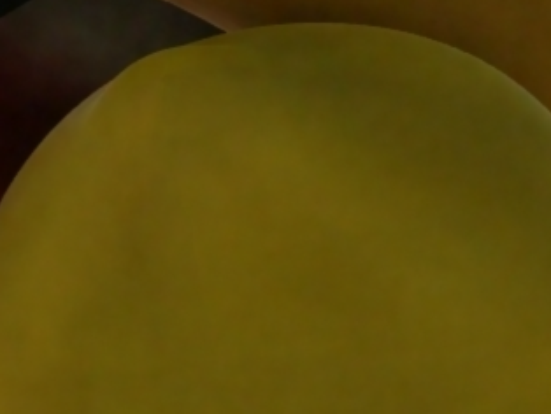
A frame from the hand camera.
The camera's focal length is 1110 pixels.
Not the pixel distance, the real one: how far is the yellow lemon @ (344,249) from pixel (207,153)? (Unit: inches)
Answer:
Estimated: 0.5 in.
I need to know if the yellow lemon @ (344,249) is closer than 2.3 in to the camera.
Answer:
no
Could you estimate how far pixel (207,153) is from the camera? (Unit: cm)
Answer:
It's about 7.7 cm away.
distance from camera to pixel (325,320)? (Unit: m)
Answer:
About 0.075 m.
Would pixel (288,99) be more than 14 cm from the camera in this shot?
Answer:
no
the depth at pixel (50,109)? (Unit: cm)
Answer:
12.9 cm or so.
